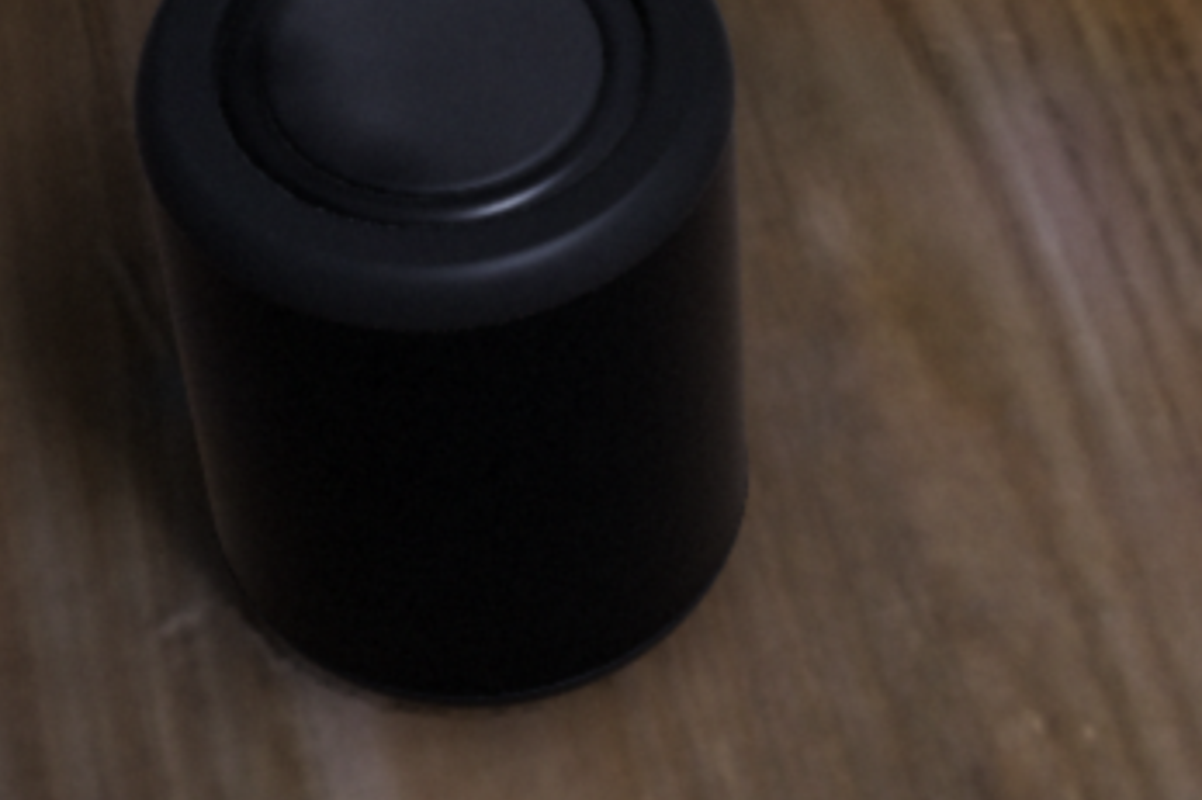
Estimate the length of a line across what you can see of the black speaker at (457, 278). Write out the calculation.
Real size ≈ 7.7 cm
Edge pixels: (177, 336), (740, 220)
Size in the image = √((740 − 177)² + (336 − 220)²) = 575 px
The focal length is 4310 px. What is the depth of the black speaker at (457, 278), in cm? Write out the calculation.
Depth = focal length × real size / size in the image = 4310 × 7.7 / 575 = 57.7 cm
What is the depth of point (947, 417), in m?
0.658
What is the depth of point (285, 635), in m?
0.624
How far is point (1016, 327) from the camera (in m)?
0.668
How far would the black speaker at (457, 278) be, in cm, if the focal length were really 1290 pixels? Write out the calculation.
Depth = focal length × real size / size in the image = 1290 × 7.7 / 575 = 17.3 cm
